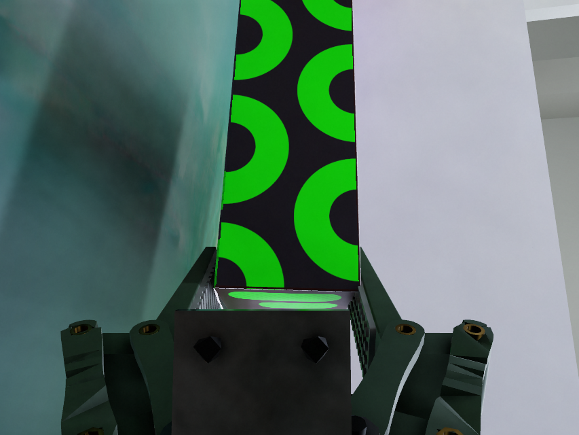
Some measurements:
### From this vantage point, how far off is the surface at (372,306)?
15.6cm

### From this vantage point, how far off is the surface at (246,58)?
21.1cm

### From this vantage point, how far off is the surface at (252,219)?
18.2cm

### From this vantage point, how far off is the surface at (425,412)?
13.6cm

### From this vantage point, how far off is the surface at (277,301)?
18.8cm

### From this vantage point, how far off is the surface at (11,333)?
19.8cm

### How far from the surface at (246,58) is the surface at (11,333)?
15.8cm

### Guess how far the surface at (377,287) is from the lens.
16.9cm

